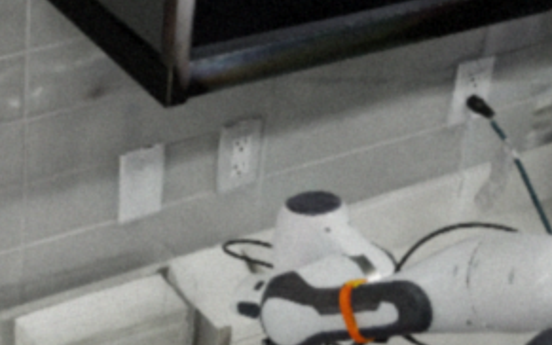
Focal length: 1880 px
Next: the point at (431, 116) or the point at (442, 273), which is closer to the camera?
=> the point at (442, 273)
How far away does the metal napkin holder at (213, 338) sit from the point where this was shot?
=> About 264 cm.
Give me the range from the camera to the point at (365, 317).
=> Estimated at 207 cm.
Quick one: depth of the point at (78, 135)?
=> Close to 254 cm.
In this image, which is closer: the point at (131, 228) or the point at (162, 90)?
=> Going with the point at (162, 90).
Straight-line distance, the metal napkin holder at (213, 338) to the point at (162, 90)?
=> Around 59 cm, point to point.
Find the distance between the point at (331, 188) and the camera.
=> About 290 cm from the camera.
